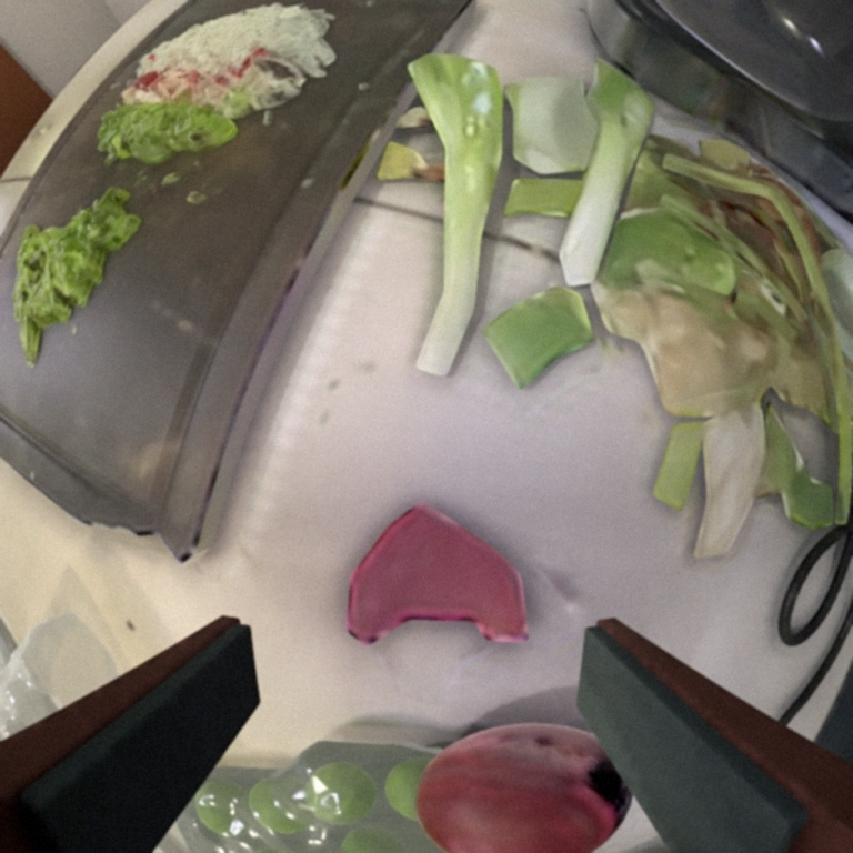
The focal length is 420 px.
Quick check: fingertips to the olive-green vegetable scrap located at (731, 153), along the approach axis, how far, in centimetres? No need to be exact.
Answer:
3 cm
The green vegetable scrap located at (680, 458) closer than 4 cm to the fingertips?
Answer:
no
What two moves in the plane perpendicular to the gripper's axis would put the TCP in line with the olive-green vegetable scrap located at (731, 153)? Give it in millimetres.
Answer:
right: 139 mm, up: 176 mm
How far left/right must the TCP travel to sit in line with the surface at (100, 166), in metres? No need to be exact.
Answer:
left: 0.16 m
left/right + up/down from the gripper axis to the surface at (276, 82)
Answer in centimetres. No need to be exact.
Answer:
left: 6 cm, up: 19 cm
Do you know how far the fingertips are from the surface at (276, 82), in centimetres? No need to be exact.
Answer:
21 cm
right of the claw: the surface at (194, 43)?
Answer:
no
